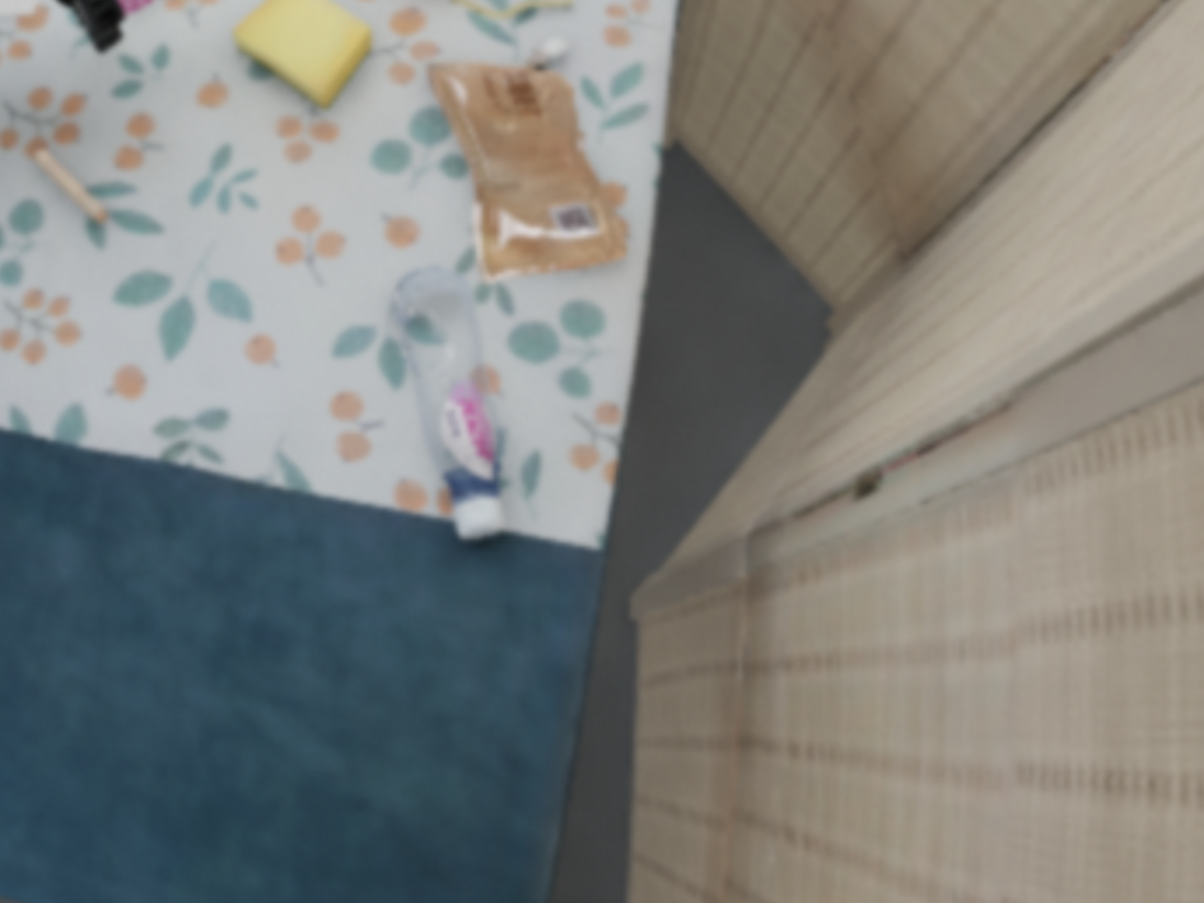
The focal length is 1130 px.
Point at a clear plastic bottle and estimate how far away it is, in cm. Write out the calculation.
Position in the image: (425, 320)
Edges: (425, 270), (478, 499)
Apparent size = √((478 − 425)² + (499 − 270)²) = 235 px
True size ≈ 16.0 cm
Distance from the camera = focal length × true size / apparent size = 1130 × 16.0 / 235 = 76.9 cm
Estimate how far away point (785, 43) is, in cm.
121.7
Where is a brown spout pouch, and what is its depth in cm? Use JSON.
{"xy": [488, 106], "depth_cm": 82.6}
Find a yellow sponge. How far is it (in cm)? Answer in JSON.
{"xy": [295, 47], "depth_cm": 82.5}
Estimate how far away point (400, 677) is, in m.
0.750
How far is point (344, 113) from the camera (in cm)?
84.4
